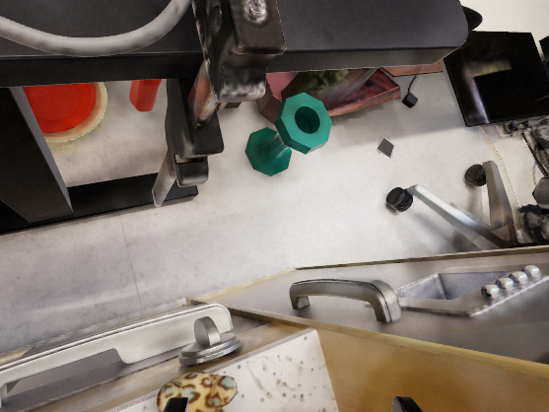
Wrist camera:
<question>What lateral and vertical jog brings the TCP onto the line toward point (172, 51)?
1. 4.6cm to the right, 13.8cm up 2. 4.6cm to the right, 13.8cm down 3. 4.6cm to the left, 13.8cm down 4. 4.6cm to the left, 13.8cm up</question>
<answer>4.</answer>
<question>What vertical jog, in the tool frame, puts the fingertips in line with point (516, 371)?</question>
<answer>0.6cm up</answer>
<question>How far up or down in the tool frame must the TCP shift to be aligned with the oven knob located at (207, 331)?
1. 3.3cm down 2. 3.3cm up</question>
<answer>1.</answer>
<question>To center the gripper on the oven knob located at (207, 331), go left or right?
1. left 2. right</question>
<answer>1.</answer>
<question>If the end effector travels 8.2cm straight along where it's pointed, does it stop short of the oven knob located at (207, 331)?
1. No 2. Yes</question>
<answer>2.</answer>
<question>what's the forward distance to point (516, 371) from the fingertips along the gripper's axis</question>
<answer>1.5cm</answer>
